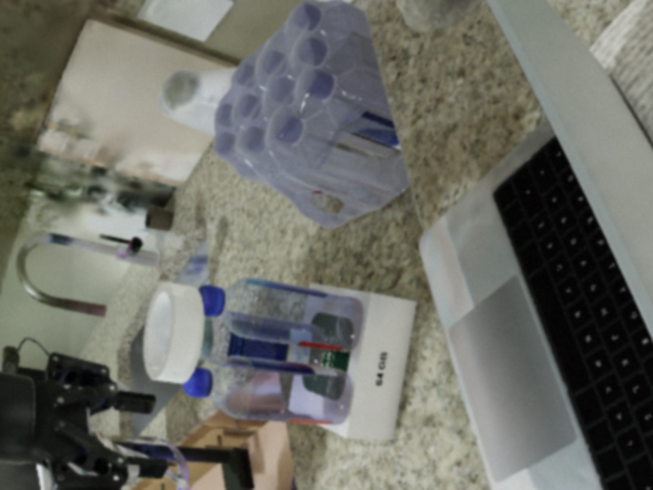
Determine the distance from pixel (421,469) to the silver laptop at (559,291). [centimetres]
34.8 centimetres
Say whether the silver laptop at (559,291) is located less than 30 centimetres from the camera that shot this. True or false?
false
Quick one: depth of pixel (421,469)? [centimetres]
69.7 centimetres
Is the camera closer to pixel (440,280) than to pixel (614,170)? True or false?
false
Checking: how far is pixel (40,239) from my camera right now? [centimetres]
145.1 centimetres
